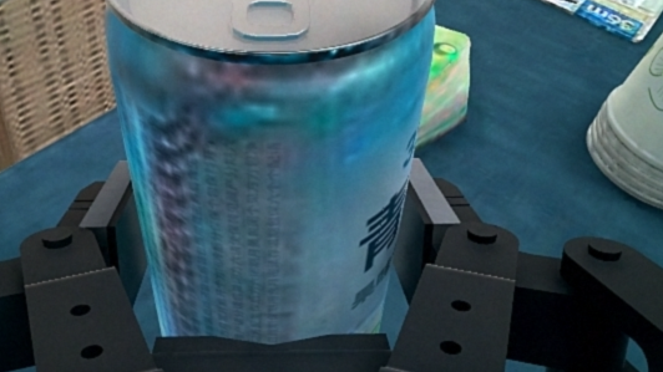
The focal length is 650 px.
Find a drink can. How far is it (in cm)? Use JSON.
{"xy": [237, 227], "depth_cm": 10.4}
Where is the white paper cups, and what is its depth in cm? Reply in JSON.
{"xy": [632, 159], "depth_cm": 31.1}
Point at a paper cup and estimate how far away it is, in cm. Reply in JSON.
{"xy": [649, 182], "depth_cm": 30.9}
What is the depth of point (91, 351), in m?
0.075
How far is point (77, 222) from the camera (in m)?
0.127
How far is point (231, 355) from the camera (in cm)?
8.2
